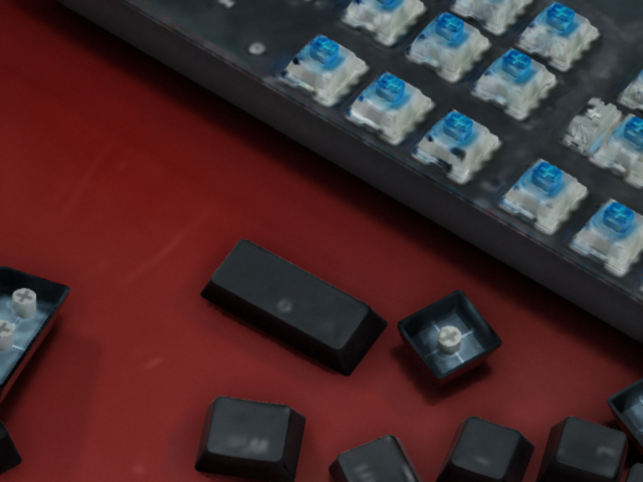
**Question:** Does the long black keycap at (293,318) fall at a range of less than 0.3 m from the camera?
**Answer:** Nope.

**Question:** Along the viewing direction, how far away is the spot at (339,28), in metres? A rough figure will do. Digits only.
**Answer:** 0.56

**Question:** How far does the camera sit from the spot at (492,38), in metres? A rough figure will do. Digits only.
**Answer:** 0.56

